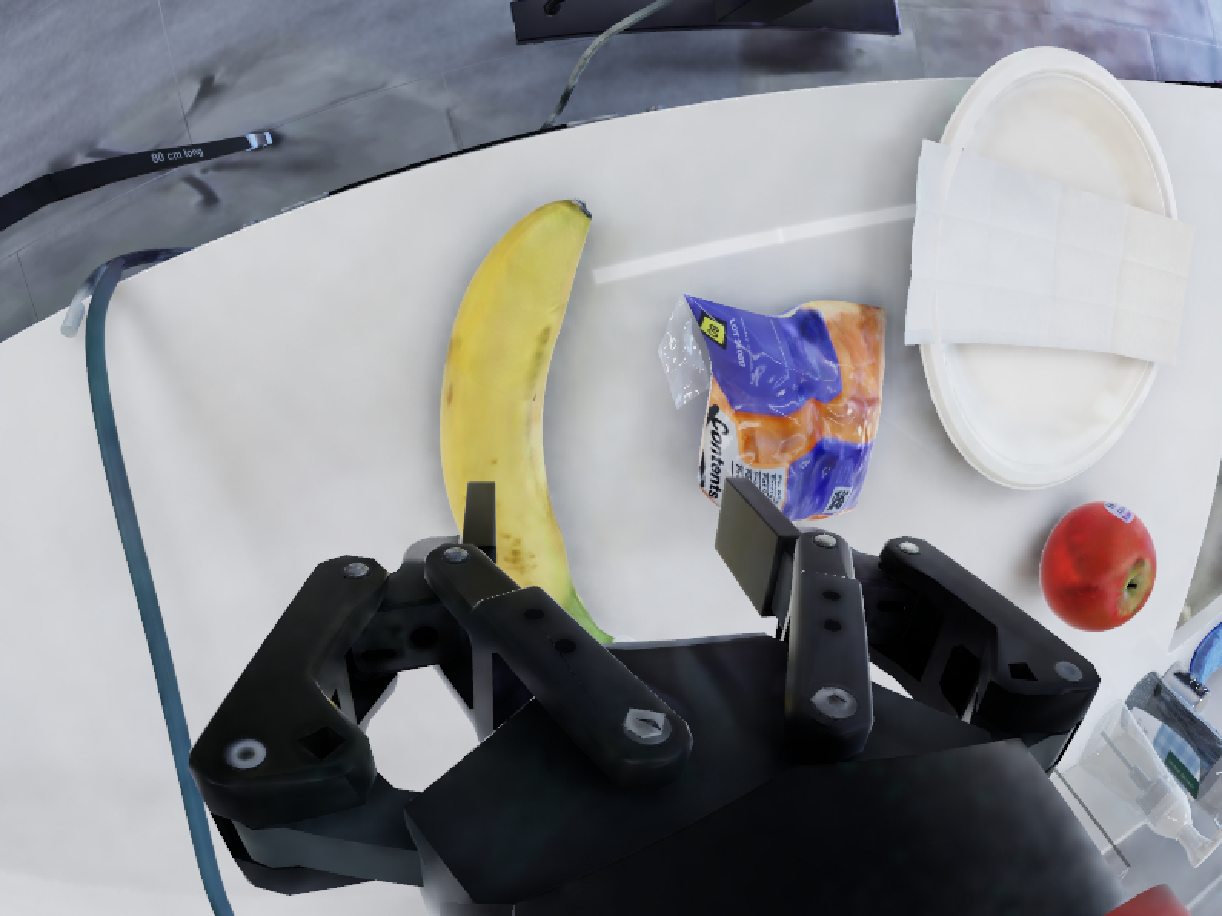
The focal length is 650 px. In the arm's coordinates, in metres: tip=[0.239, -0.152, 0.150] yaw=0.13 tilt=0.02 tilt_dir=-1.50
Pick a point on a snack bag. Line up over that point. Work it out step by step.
Snack bag: pixel (784, 398)
Where the gripper would land: (567, 400)
Offset right in the picture ≈ 0.076 m
Offset up in the picture ≈ 0.013 m
Picture right, in the arm's axes = (cos(yaw), sin(yaw)) = (cos(0.13), sin(0.13)) = (0.992, 0.130)
Picture up, in the arm's axes = (-sin(yaw), cos(yaw)) = (-0.130, 0.992)
Move = offset right × picture right + offset up × picture up = 0.076 × (0.992, 0.130) + 0.013 × (-0.130, 0.992) = (0.074, 0.023) m
Goal = tip + move = (0.239, -0.152) + (0.074, 0.023) = (0.313, -0.129) m
Distance to move = √(0.074² + 0.023²) = 0.077 m
Lined up already (within 0.02 m)? 0.077 ≥ 0.02, so no
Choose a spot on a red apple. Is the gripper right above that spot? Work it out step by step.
Red apple: pixel (1084, 554)
Where the gripper would land: (567, 400)
Offset right in the picture ≈ 0.292 m
Offset up in the picture ≈ -0.070 m
Picture right, in the arm's axes = (cos(yaw), sin(yaw)) = (cos(0.13), sin(0.13)) = (0.992, 0.130)
Picture up, in the arm's axes = (-sin(yaw), cos(yaw)) = (-0.130, 0.992)
Move = offset right × picture right + offset up × picture up = 0.292 × (0.992, 0.130) + (-0.070) × (-0.130, 0.992) = (0.299, -0.031) m
Goal = tip + move = (0.239, -0.152) + (0.299, -0.031) = (0.538, -0.183) m
Distance to move = √(0.299² + (-0.031)²) = 0.301 m
Lined up (within 0.02 m)? 0.301 ≥ 0.02, so no
